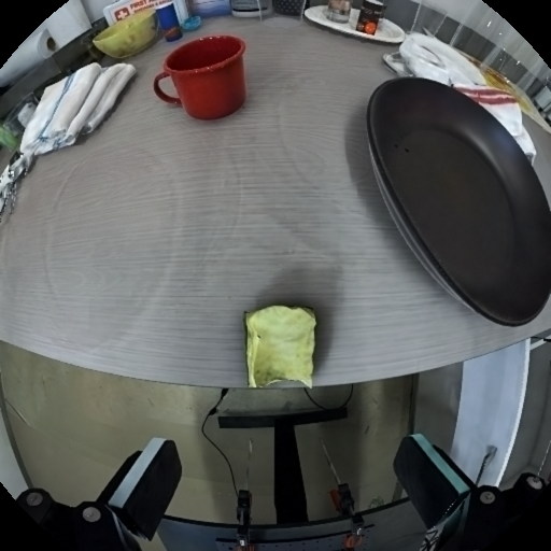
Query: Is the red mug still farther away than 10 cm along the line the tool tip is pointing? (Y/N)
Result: Y
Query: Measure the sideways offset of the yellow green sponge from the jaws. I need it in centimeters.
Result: Left 0.8 cm
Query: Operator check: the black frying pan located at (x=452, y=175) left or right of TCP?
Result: Right
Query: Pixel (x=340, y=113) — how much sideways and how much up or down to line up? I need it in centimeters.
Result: Right 7.5 cm, up 26.0 cm
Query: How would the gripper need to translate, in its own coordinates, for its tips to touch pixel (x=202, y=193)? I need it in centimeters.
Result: Left 7.7 cm, up 14.3 cm, forward 14.1 cm
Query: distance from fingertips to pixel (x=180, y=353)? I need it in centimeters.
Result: 14.2 cm
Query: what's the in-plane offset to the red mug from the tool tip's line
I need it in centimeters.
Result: Left 10.3 cm, up 32.2 cm
